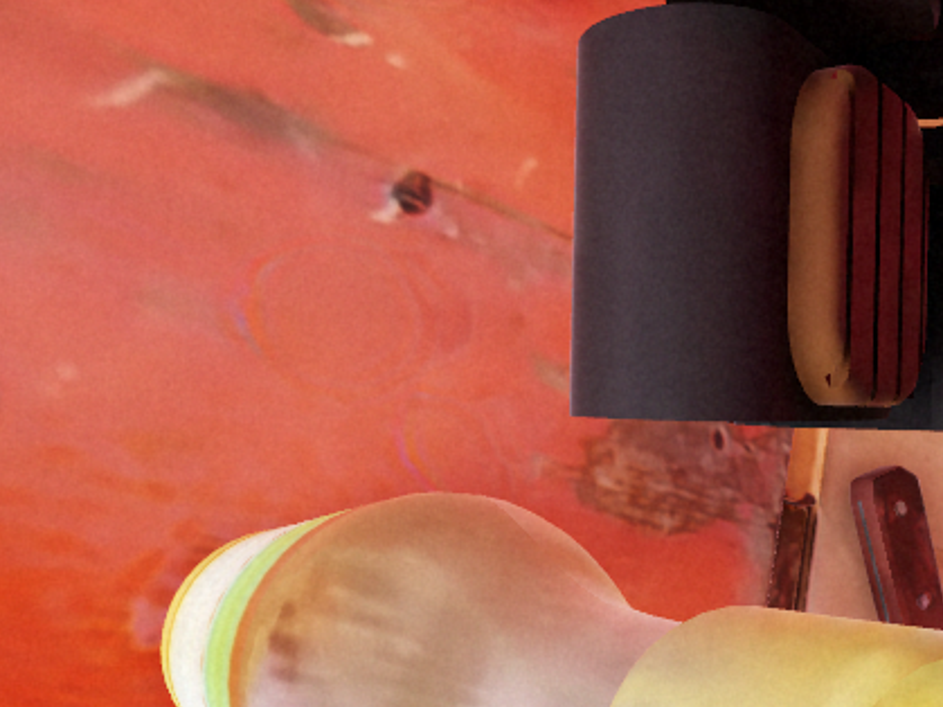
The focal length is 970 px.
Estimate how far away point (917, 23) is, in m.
0.058
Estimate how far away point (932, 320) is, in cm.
6.7
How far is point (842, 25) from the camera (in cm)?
5.8
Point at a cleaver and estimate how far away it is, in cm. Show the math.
Pixel: (905, 570)
Edges: (864, 560), (933, 545)
Apparent span = sqrt((933 - 864)^2 + (560 - 545)^2) = 71 px
Actual span ≈ 3.1 cm
Depth = focal length * actual span / apparent span = 970 * 3.1 / 71 = 42.4 cm
